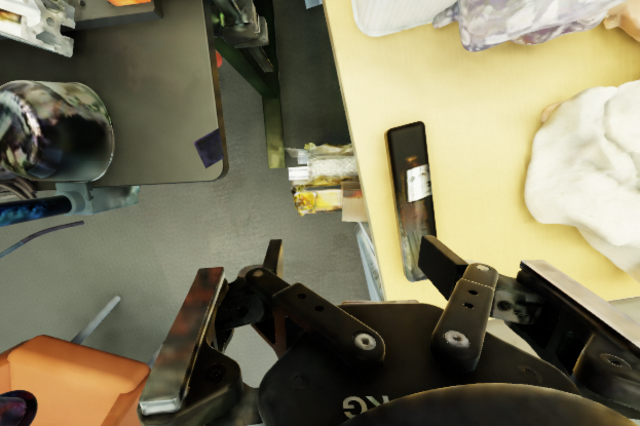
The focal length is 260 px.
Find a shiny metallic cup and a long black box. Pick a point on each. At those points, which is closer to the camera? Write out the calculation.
Shiny metallic cup: at (55, 130), depth ≈ 20.4 cm
Long black box: at (409, 140), depth ≈ 29.6 cm
Compare the depths: 20.4 < 29.6
Closer to the camera: shiny metallic cup
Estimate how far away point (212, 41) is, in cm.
23.5
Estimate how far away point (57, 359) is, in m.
0.867
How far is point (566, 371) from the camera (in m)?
0.088
